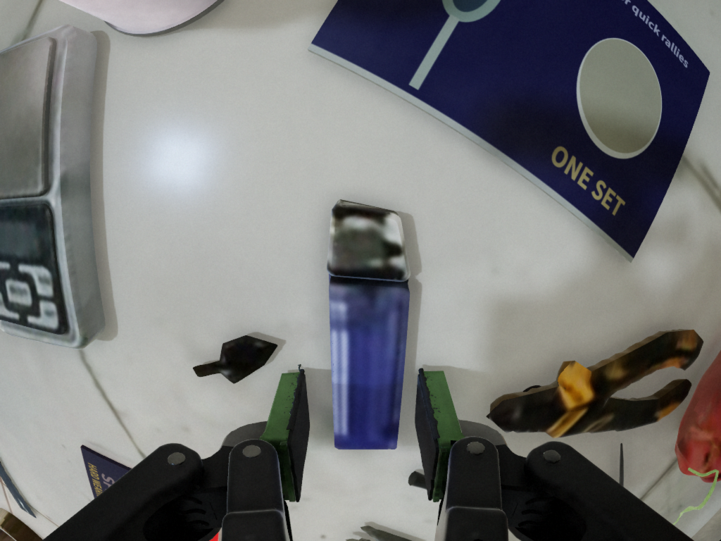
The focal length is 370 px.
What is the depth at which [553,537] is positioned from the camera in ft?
0.23

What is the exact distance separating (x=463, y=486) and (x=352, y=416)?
58 millimetres

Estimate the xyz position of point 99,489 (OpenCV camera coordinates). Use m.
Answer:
(-0.148, 0.124, 0.149)

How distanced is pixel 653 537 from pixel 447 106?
4.67 inches

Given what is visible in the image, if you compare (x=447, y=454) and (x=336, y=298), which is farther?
(x=336, y=298)

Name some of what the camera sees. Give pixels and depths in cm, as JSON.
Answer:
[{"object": "blue lighter", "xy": [362, 274], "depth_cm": 10.5}]

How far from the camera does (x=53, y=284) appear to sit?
9.9 cm

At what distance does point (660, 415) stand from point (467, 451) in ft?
0.40

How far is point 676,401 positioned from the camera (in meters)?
0.12

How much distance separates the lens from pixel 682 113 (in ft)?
0.31

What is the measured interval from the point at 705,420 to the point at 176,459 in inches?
7.75

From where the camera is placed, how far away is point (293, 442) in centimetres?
8.9

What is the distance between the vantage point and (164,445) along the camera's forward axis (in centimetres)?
7.7

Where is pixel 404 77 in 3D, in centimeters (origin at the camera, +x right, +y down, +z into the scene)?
(1.3, -5.5, 9.7)

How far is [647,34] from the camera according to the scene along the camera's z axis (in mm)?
88

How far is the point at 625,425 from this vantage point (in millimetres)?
121
